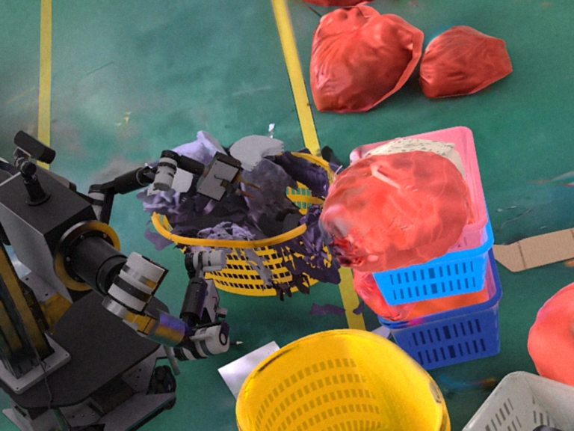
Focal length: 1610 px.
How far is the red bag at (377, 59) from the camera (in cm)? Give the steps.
Actual size ≈ 40.4 cm
Edges: (310, 57), (417, 61)
Apparent size = sqrt((417 - 310)^2 + (61 - 57)^2) = 107 px
Depth = focal length * actual size / apparent size = 1610 * 40.4 / 107 = 607.9 cm
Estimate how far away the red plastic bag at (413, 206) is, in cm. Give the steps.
Actual size ≈ 42.7 cm
Edges: (319, 226), (470, 194)
Apparent size = sqrt((470 - 319)^2 + (226 - 194)^2) = 154 px
Depth = focal length * actual size / apparent size = 1610 * 42.7 / 154 = 446.4 cm
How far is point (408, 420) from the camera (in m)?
4.427
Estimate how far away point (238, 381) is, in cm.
489.8
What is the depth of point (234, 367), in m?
4.956
